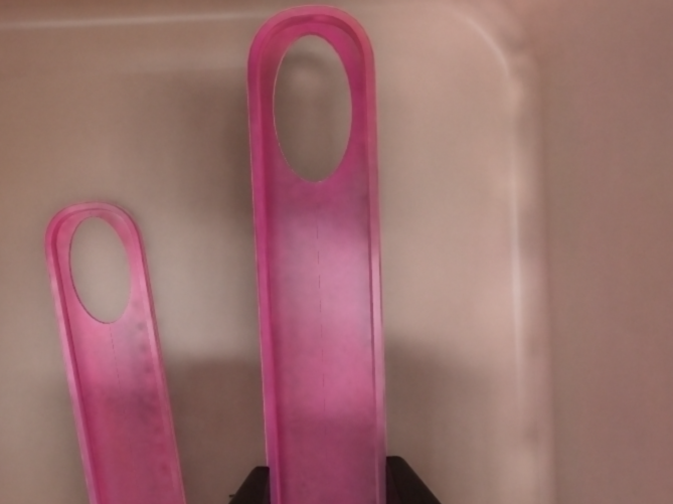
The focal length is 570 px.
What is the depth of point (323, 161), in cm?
14.8
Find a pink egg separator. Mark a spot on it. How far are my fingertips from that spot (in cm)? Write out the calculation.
Where the fingertips would meet: at (327, 484), depth ≈ 11.3 cm
Pink egg separator: at (313, 364), depth ≈ 11.1 cm
Forward = object depth − fingertip depth = 11.1 − 11.3 = -0.2 cm
Right of the fingertips ≈ -0.3 cm
Down from the fingertips ≈ -2.4 cm
Straight-line distance = √(forward² + right² + down²) = √((-0.2)² + (-0.3)² + (-2.4)²) = 2.4 cm
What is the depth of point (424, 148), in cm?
15.1
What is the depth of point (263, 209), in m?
0.105
